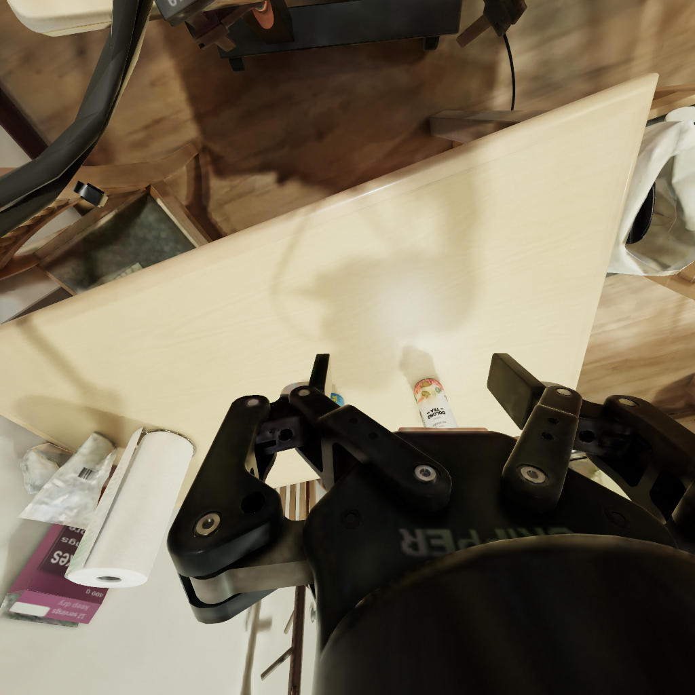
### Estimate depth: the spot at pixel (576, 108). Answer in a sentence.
The depth of the spot at pixel (576, 108) is 362 mm.

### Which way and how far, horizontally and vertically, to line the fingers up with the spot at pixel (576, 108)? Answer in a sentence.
The in-plane displacement between the gripper axis and the spot at pixel (576, 108) amounts to 248 mm to the right and 208 mm up.

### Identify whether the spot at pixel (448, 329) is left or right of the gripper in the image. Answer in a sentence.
From the hand's current position, the spot at pixel (448, 329) is to the right.

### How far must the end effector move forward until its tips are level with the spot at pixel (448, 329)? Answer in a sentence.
Looking down the gripper's axis, the fingertips are behind the spot at pixel (448, 329) by 388 mm.

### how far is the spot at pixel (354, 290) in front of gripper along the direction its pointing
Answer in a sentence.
Looking down the gripper's axis, the fingertips are behind the spot at pixel (354, 290) by 350 mm.

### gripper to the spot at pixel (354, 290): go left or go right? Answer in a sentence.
Relative to the gripper, the spot at pixel (354, 290) is on the left.

